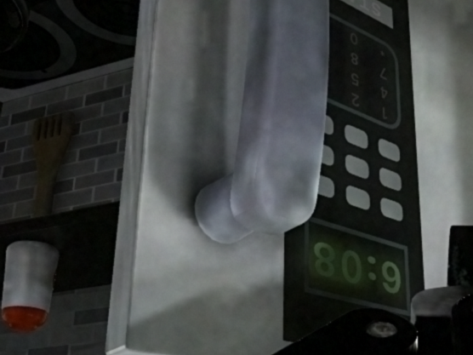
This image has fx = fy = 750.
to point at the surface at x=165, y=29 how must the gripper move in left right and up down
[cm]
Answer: 7.0 centimeters to the left / 4.9 centimeters up
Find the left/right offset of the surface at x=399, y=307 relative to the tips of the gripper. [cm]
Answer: 1.4 centimeters to the left
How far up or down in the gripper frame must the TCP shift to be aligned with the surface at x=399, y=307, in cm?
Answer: 2.1 centimeters down
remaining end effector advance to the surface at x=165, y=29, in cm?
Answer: around 2.0 centimeters
